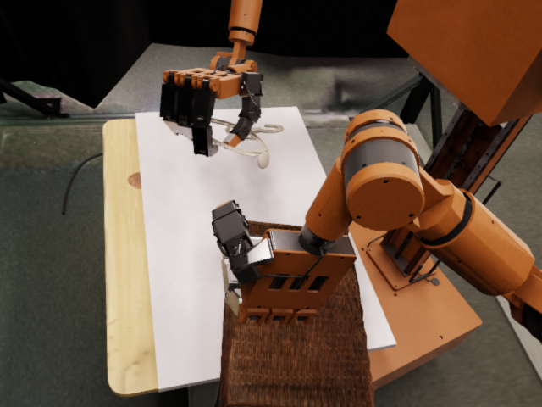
[request] Estimate the camera's range to the plastic clothes hanger at (262,163).
(1) 0.842 m (2) 0.241 m (3) 0.450 m
[reply] 1
[request] Estimate the camera's range to the spot at pixel (207,181).
(1) 0.777 m (2) 1.224 m (3) 1.930 m (4) 3.042 m
[reply] 2
[request] Estimate the camera's range to the spot at pixel (229,203).
(1) 0.647 m (2) 0.414 m (3) 0.264 m
[reply] 1
[request] Estimate the camera's range to the spot at pixel (388,156).
(1) 0.168 m (2) 0.395 m (3) 0.258 m (4) 0.110 m
[reply] 2
[request] Estimate the camera's range to the spot at pixel (258,139).
(1) 1.574 m (2) 0.615 m (3) 0.984 m (4) 0.384 m
[reply] 3
[request] Estimate the camera's range to the spot at pixel (194,254).
(1) 1.073 m (2) 0.582 m
[reply] 1
[request] Let me check the distance from the spot at pixel (194,254) to the plastic clothes hanger at (262,163).
(1) 1.576 m (2) 0.732 m (3) 0.340 m
[reply] 3
[request] Between the spot at pixel (242,147) and the spot at pixel (338,169), which is nearer the lens?
(1) the spot at pixel (242,147) (2) the spot at pixel (338,169)
[reply] 2
